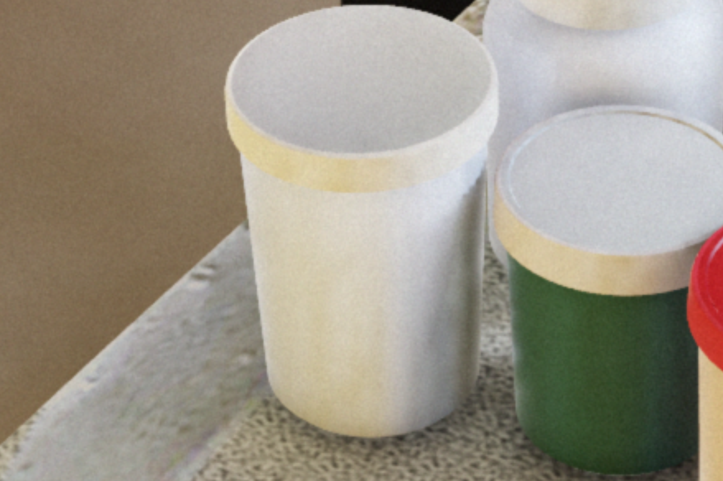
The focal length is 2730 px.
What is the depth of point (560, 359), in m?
0.92
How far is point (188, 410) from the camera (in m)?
0.99
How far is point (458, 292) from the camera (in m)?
0.94
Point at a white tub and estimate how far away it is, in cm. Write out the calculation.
Position in the image: (409, 165)
Endpoints: (361, 5), (361, 436)
Size in the image = 436 - 5 = 431 px
Actual size ≈ 15.1 cm
Distance = focal length × actual size / size in the image = 2730 × 15.1 / 431 = 95.6 cm
